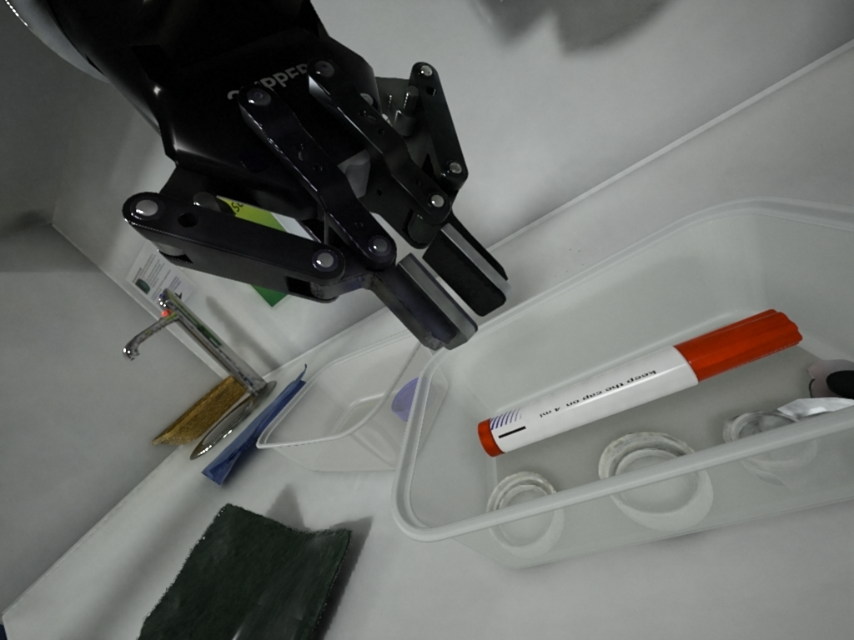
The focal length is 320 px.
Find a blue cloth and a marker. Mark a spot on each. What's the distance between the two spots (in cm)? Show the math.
Blue cloth: at (218, 469), depth ≈ 42.8 cm
Marker: at (603, 392), depth ≈ 14.2 cm
Difference across the image ≈ 40.0 cm
Depth difference = 42.8 − 14.2 = 28.6 cm
Straight-line distance = √(difference across the image² + depth difference²) = √(40.0² + 28.6²) = 49.2 cm
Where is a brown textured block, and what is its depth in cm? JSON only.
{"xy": [209, 409], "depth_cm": 82.1}
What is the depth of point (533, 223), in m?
0.481
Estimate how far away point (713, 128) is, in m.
0.353
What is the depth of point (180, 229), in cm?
8.7
